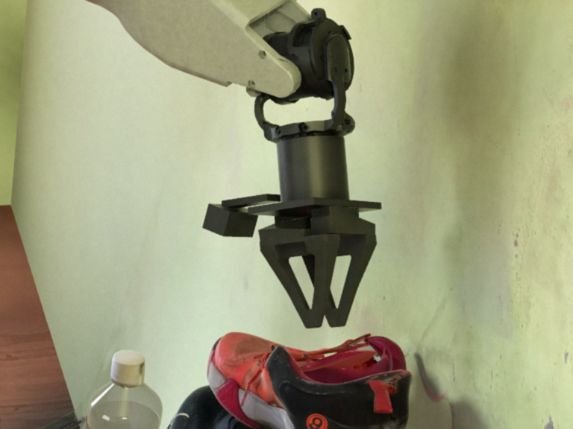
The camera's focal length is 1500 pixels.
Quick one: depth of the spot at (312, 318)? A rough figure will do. 1.2 m
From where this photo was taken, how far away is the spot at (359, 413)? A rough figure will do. 1.2 m
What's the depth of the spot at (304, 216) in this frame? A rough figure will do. 1.3 m
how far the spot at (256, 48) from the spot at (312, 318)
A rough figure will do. 0.2 m
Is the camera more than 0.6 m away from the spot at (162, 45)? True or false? true
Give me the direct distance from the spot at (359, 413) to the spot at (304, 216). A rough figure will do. 0.2 m
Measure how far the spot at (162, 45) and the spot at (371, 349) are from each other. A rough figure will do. 0.3 m
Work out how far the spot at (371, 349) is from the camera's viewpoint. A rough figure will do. 1.3 m
